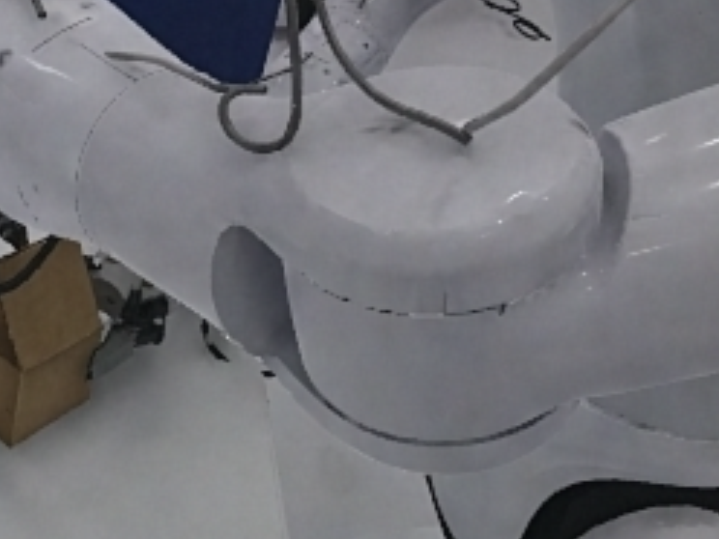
**Say whether the spot at (442, 314) is located less than 22 cm from the camera that shot this.
1: No
2: Yes**
1

**Say whether the spot at (517, 470) is located less than 40 cm from the camera that shot this.
1: Yes
2: No**
2

**Say whether the spot at (323, 175) is located less than 20 cm from the camera that shot this.
1: No
2: Yes**
1

**Say whether the spot at (337, 360) is located less than 81 cm from the camera that shot this.
1: Yes
2: No**
1

**Say whether the spot at (273, 470) is located less than 130 cm from the camera that shot this.
1: No
2: Yes**
2

**Say whether the spot at (714, 218) is located less than 60 cm from the camera that shot this.
1: Yes
2: No**
1

